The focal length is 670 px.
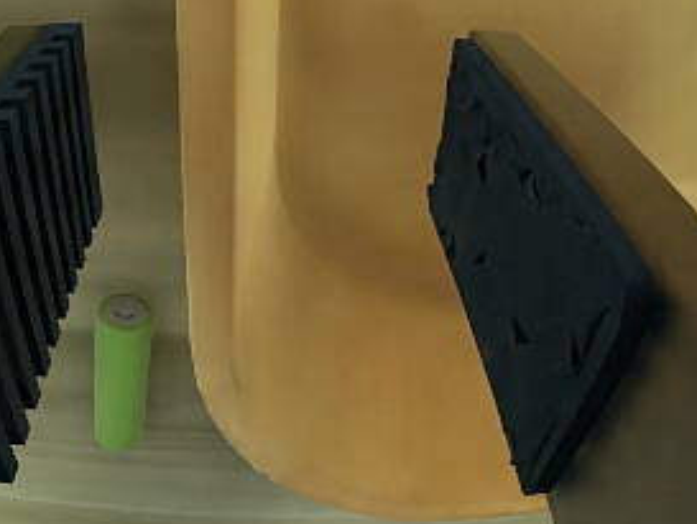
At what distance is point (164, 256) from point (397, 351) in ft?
0.192

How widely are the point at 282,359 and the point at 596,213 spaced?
0.264 ft

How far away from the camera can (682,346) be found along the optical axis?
0.034 metres

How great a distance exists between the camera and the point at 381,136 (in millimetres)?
139

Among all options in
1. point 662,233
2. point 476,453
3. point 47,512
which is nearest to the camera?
point 662,233

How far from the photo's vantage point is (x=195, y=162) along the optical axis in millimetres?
71

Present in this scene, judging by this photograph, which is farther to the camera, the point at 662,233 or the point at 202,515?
the point at 202,515

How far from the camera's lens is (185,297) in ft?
0.533

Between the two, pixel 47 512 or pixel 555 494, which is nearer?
pixel 555 494

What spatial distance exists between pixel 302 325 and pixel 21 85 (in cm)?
8.3

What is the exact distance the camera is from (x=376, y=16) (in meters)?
0.122

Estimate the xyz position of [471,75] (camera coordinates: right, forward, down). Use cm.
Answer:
(1.2, 6.4, -1.8)

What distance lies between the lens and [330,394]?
12.5 centimetres

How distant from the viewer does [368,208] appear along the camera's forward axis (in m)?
0.149

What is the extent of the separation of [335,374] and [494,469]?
0.037 metres

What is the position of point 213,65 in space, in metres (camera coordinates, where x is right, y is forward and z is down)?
(-0.013, 0.064, -0.020)

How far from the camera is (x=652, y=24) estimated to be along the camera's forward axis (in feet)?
0.425
